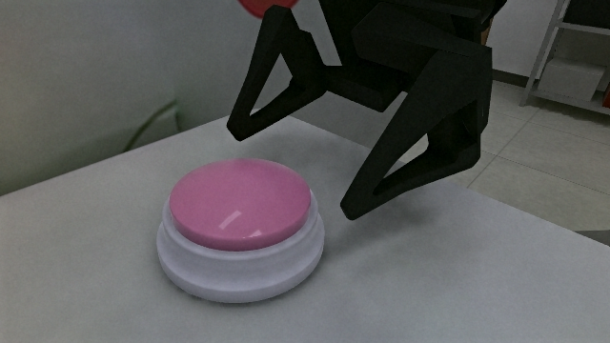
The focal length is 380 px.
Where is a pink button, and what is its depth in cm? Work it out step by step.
Location: (254, 204)
Edges: (158, 230), (325, 230)
Apparent span = 325 - 158 = 167 px
True span ~ 8.4 cm
Distance = focal length * true span / apparent span = 380 * 8.4 / 167 = 19.1 cm
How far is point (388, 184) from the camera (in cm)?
18.1
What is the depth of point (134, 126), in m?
0.314
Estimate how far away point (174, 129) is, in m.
0.345
